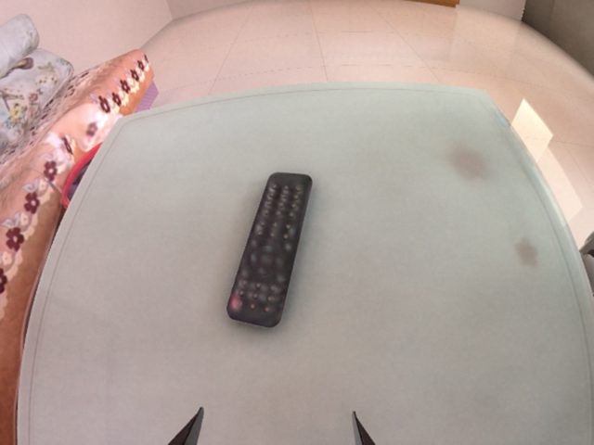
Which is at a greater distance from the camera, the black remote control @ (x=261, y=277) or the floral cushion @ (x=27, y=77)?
floral cushion

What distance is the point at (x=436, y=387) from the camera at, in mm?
169

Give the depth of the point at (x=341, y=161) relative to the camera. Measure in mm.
302

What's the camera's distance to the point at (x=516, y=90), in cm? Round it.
113

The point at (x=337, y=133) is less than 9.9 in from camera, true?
No.

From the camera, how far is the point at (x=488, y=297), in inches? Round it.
8

